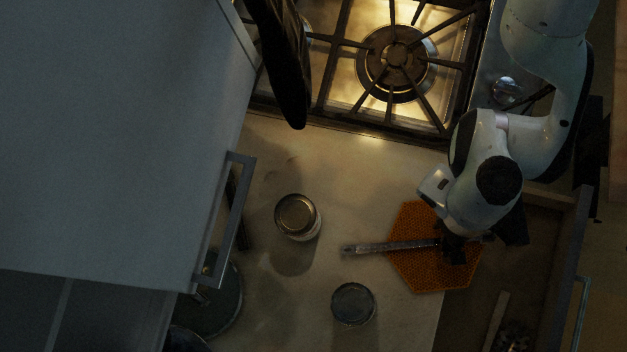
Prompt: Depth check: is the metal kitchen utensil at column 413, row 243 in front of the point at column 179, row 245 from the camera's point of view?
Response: no

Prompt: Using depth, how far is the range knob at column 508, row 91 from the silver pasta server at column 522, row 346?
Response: 51 centimeters

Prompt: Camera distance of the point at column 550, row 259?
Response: 170 centimeters

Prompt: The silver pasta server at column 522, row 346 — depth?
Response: 166 centimeters

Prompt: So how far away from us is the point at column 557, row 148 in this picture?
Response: 124 centimeters

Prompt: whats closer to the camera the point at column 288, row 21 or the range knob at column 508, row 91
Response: the point at column 288, row 21

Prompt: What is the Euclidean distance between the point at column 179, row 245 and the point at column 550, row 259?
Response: 99 centimeters

